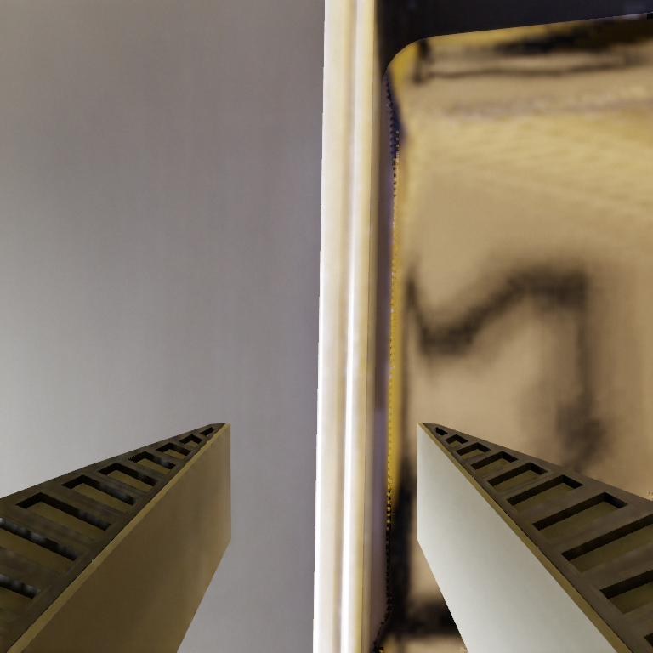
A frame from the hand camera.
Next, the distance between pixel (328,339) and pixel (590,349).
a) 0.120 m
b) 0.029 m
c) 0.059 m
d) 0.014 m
a) 0.120 m
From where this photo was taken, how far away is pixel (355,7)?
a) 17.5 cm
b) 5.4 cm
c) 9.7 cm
c) 9.7 cm
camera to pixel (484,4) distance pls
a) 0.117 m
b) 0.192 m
a) 0.117 m
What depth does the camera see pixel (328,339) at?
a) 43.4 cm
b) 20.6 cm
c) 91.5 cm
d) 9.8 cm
d) 9.8 cm
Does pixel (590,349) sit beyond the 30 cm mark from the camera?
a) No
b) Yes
a) No
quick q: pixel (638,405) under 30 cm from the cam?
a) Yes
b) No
a) Yes
